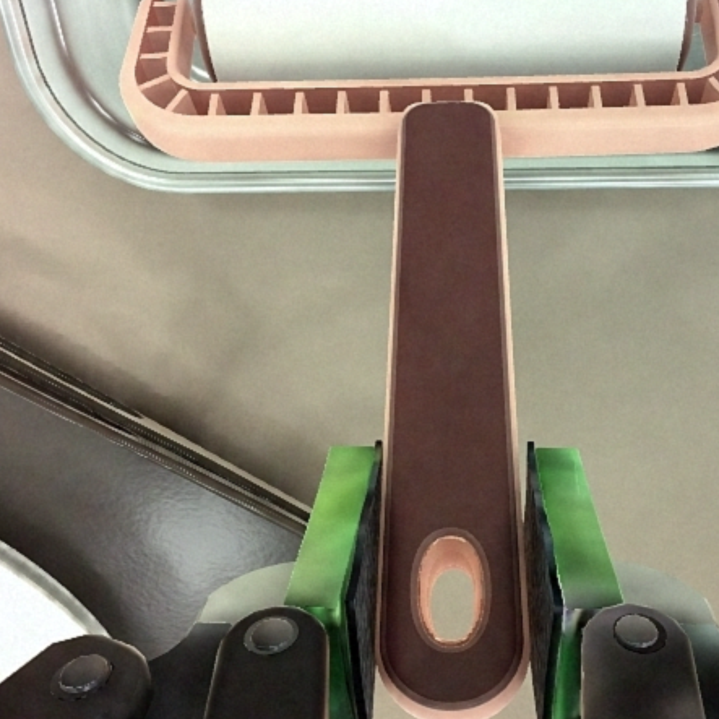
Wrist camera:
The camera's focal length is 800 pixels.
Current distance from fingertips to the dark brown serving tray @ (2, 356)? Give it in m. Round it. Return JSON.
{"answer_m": 0.16}
